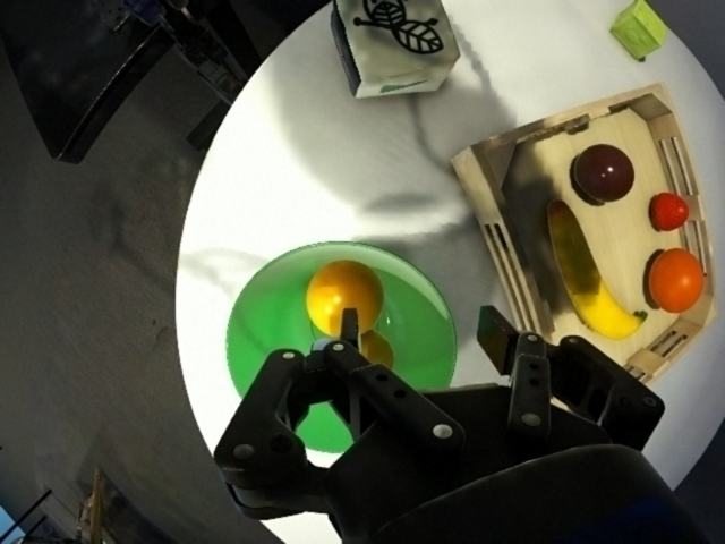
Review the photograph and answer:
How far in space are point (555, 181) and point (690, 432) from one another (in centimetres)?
55.7

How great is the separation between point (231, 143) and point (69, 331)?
4.932ft

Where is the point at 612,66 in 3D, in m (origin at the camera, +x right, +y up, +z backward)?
(0.299, 0.246, -0.253)

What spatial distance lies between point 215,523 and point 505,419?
70.54 inches

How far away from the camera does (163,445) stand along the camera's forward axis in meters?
1.110

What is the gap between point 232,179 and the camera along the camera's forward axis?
269 mm

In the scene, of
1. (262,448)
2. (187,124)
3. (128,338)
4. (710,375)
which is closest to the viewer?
(262,448)

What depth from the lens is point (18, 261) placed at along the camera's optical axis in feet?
3.312

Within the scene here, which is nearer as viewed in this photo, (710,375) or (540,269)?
(540,269)

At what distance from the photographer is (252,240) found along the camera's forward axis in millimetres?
276

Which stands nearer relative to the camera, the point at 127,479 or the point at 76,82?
the point at 76,82

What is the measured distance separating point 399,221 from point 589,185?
18.0 centimetres

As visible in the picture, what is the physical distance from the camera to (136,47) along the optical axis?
216 mm

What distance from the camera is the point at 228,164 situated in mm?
267

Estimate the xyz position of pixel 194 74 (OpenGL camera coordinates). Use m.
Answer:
(-0.622, 0.731, -0.940)

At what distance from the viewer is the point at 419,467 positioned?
69 mm

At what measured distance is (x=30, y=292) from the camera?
102.9 cm
